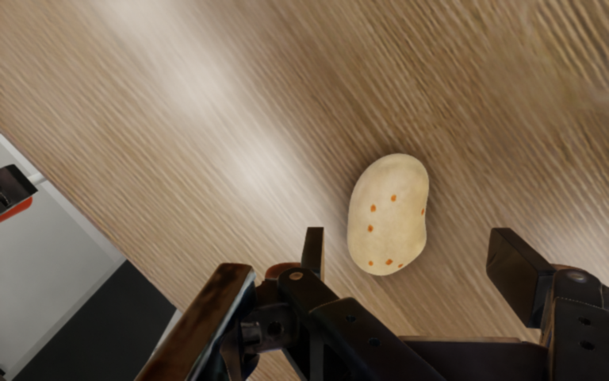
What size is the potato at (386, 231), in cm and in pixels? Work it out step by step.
Actual span ≈ 5.9 cm
Opposite edges: (384, 275), (390, 154)
Span in the image = √((390 - 384)² + (275 - 154)²) = 121 px
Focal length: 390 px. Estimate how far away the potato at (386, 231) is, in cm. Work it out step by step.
Distance = focal length × actual span / span in the image = 390 × 5.9 / 121 = 19.0 cm
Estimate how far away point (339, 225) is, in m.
0.212
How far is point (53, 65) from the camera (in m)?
0.193
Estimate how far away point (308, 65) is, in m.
0.186
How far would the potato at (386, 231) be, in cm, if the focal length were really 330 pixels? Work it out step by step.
Distance = focal length × actual span / span in the image = 330 × 5.9 / 121 = 16.1 cm
